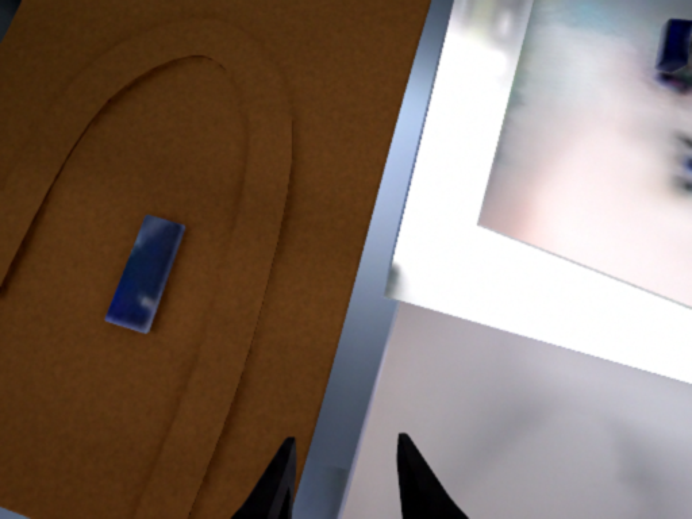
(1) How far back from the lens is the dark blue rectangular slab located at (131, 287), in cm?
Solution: 17.0 centimeters
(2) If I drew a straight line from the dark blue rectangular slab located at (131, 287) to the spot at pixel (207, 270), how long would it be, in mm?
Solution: 38 millimeters
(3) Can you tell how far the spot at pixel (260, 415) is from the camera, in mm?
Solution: 164 millimeters
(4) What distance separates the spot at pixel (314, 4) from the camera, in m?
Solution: 0.196 meters
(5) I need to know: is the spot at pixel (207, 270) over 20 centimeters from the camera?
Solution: No
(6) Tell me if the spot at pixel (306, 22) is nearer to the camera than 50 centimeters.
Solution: Yes
